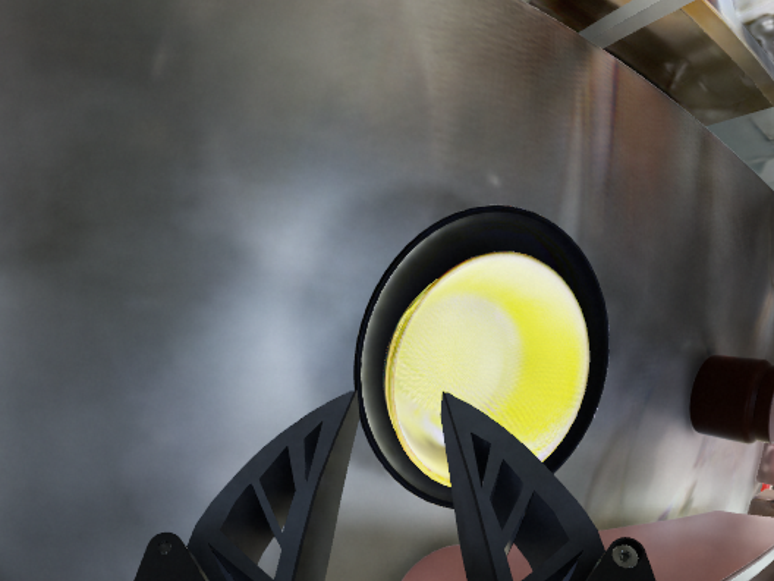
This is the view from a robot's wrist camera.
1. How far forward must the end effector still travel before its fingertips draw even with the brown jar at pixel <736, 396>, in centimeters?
I'd say 13.0 cm.
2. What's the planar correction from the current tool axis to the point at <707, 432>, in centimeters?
You'd move 29.9 cm right and 20.6 cm down.
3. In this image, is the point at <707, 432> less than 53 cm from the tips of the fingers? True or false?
True.
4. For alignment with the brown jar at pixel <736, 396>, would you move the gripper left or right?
For the brown jar at pixel <736, 396>, it's right.
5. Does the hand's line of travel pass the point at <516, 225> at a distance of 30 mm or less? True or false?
False.
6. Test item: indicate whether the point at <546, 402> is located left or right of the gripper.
From what I can see, right.
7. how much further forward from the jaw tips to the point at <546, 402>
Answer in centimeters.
7.5 cm forward.
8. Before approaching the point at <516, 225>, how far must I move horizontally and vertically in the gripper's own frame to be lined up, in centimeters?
You'd move 5.9 cm right and 1.4 cm up.
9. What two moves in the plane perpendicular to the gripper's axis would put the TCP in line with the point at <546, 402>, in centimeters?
Shift 7.8 cm right and 7.2 cm down.
